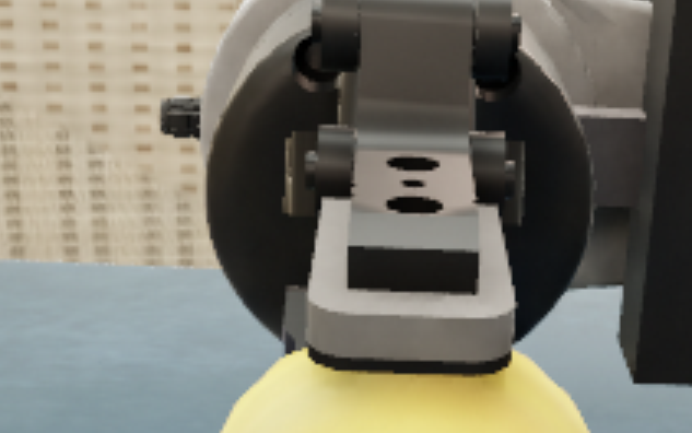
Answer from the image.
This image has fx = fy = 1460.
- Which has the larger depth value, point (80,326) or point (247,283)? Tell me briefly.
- My answer is point (80,326).
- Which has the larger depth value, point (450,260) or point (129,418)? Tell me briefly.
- My answer is point (129,418).
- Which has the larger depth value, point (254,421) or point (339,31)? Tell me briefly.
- My answer is point (339,31).
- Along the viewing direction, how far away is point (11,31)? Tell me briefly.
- Roughly 110.3cm from the viewpoint.
